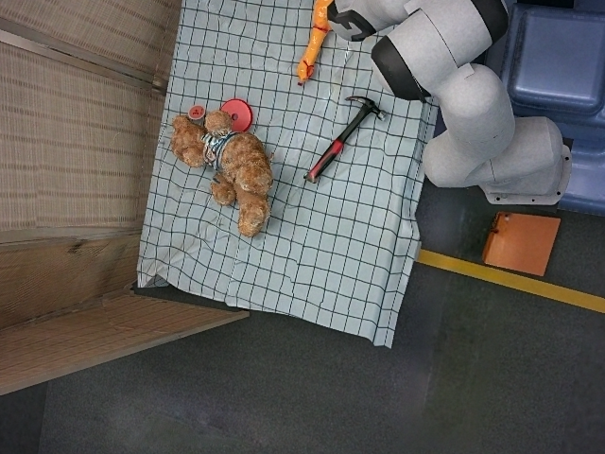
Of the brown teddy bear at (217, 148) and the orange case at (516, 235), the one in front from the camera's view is the brown teddy bear.
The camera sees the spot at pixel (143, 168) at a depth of 2.2 m.
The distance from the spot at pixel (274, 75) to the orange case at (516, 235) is 1.0 m.
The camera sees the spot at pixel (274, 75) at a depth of 1.9 m.
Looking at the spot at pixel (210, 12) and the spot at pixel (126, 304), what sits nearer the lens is the spot at pixel (210, 12).
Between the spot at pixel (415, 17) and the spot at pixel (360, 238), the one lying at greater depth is the spot at pixel (360, 238).
